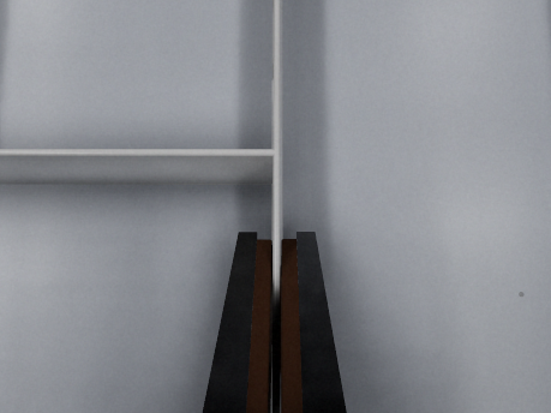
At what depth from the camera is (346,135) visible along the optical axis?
134 millimetres

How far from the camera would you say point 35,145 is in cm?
13.4

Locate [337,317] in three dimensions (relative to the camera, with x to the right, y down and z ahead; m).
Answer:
(0.014, 0.024, 0.127)

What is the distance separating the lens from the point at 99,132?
0.442ft

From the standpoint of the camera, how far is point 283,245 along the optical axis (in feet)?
0.372

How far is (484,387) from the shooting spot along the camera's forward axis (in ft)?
0.408

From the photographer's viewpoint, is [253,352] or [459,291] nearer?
[253,352]

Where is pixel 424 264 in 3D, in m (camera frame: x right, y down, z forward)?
(0.033, 0.013, 0.129)

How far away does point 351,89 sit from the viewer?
0.136m

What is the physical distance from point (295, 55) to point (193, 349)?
0.234 feet

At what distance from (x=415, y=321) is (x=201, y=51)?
0.260ft

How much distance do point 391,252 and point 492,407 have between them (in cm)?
3.9

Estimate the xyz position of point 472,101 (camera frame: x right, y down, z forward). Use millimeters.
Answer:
(46, -24, 135)

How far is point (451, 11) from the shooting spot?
139 millimetres

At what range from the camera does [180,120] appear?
0.135 metres

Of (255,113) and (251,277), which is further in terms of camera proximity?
(255,113)

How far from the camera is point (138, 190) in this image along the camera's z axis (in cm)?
13.2

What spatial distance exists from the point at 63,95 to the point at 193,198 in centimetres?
4.0

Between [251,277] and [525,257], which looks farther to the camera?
[525,257]

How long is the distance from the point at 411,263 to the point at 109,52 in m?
0.085

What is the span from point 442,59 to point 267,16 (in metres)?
0.043
